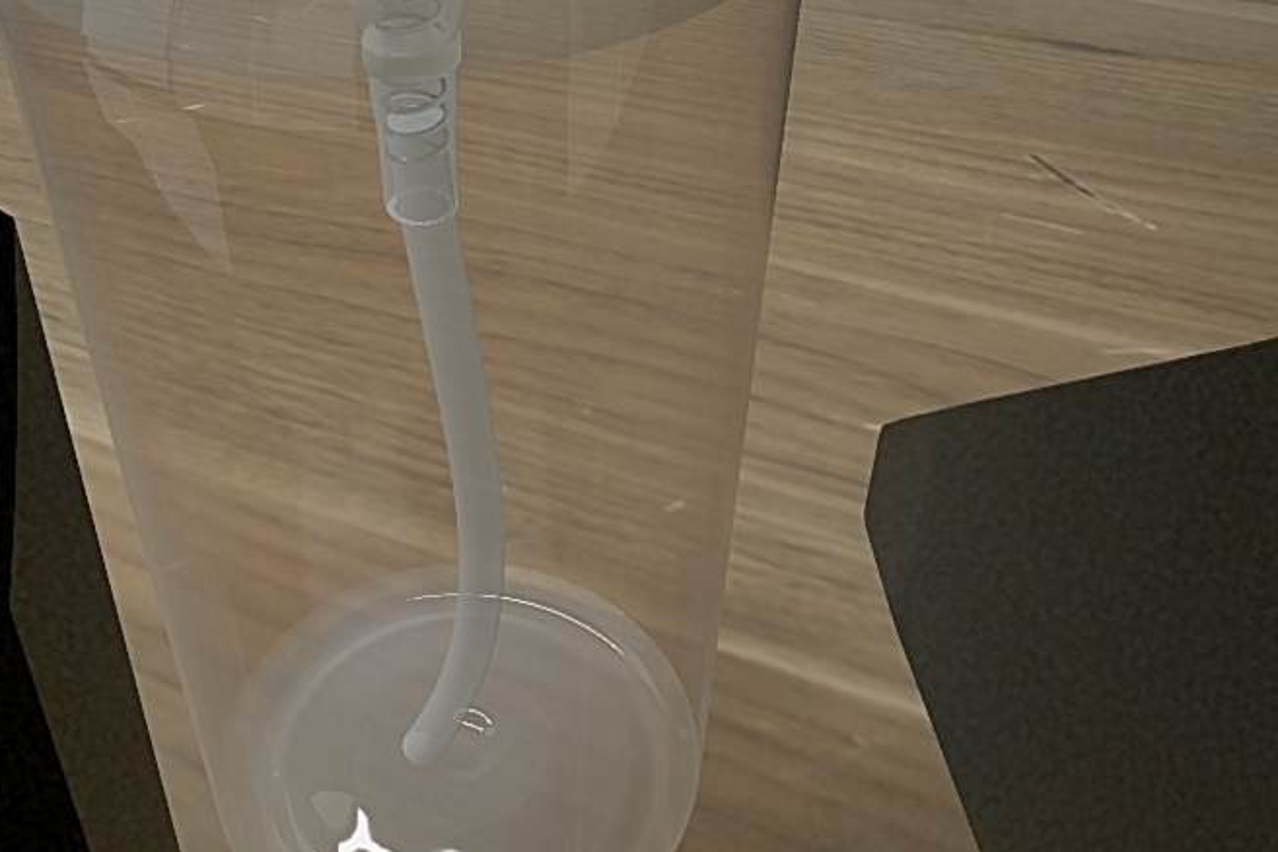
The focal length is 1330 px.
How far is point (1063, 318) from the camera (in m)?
0.280
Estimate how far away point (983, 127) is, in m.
0.341
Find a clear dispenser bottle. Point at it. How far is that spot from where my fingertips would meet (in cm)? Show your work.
Where the fingertips would meet: at (474, 467), depth ≈ 12.3 cm
Clear dispenser bottle: at (345, 92), depth ≈ 8.9 cm
Ahead = object depth - fingertip depth = 8.9 - 12.3 = -3.4 cm
Right of the fingertips ≈ -0.7 cm
Down from the fingertips ≈ -2.8 cm
Total distance = √(ahead² + right² + down²) = √((-3.4)² + (-0.7)² + (-2.8)²) = 4.5 cm
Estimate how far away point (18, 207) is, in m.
0.315
